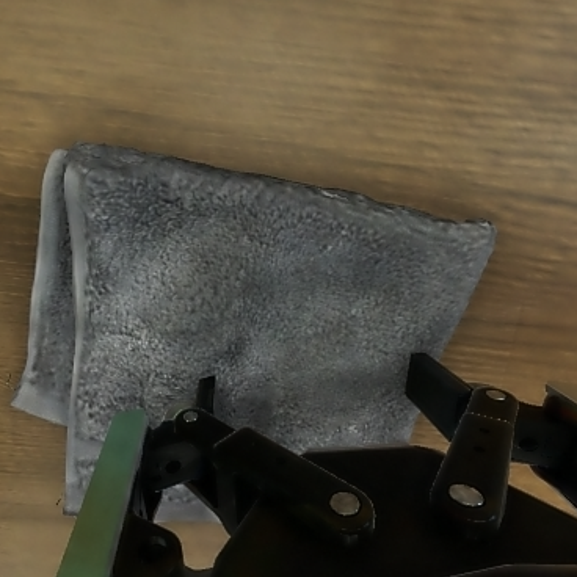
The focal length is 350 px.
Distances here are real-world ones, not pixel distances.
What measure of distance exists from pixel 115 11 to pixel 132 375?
0.455 ft

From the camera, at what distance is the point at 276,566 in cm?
6.2

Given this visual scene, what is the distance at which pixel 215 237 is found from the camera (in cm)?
13.0

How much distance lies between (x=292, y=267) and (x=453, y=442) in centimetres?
7.8

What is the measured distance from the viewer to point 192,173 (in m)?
0.123

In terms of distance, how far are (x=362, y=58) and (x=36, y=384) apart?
198 millimetres

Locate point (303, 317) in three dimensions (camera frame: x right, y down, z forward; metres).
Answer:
(0.003, 0.014, 0.151)

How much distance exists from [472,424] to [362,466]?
3.3cm

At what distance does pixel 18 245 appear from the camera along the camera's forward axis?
5.38 inches

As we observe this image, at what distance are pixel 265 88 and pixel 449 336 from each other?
12.8 cm

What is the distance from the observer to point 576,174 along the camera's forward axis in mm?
178

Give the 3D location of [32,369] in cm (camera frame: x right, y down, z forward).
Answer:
(-12.6, 4.0, 14.4)

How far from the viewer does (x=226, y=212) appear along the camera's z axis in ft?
0.416

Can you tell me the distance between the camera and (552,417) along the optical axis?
121 millimetres

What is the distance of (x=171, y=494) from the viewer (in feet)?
0.494

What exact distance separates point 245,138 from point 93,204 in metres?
0.068

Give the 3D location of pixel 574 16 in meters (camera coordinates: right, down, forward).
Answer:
(0.099, -0.096, 0.162)

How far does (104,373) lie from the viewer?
0.137 metres
